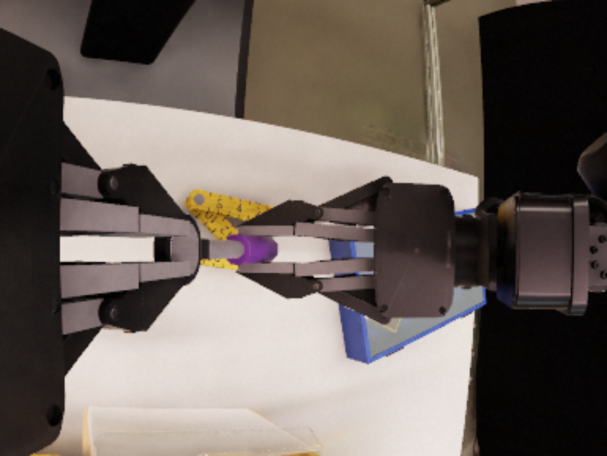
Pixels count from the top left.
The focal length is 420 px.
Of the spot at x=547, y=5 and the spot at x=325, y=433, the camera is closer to the spot at x=325, y=433.
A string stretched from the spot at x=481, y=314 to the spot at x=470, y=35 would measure 1.3 meters.
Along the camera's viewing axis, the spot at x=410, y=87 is 1.5 meters out.
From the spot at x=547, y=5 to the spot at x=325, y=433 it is 1.9 meters.
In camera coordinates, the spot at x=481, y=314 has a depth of 1.6 meters.
